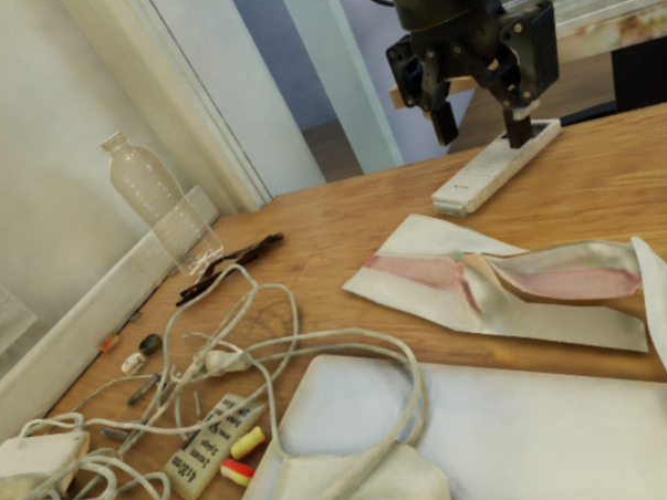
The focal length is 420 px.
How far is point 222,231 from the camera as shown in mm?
623

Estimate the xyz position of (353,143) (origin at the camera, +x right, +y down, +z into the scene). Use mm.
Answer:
(63, -403, 1652)

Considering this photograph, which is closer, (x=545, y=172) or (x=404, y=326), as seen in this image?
(x=404, y=326)

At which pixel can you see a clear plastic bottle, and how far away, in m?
(184,246), 0.509 m

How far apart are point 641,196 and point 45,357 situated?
576mm

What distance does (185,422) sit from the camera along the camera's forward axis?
1.084 ft

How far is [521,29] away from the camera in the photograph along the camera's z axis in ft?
1.010

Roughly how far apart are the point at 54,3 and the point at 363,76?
1.106 m

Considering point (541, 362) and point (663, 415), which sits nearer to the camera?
point (663, 415)

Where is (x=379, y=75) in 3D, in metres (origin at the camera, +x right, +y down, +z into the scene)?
(0.158, -0.640, 1.625)

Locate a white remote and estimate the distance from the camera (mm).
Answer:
(479, 180), 394 mm

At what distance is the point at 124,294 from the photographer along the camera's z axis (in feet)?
1.727

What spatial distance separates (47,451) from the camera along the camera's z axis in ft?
1.029

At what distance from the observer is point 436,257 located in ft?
1.107

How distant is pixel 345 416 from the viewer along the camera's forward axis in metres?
0.254

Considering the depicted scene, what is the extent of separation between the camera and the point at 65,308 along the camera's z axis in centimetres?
47.9

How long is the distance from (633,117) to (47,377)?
2.088 feet

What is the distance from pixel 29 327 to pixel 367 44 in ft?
4.797

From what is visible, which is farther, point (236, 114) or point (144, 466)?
point (236, 114)
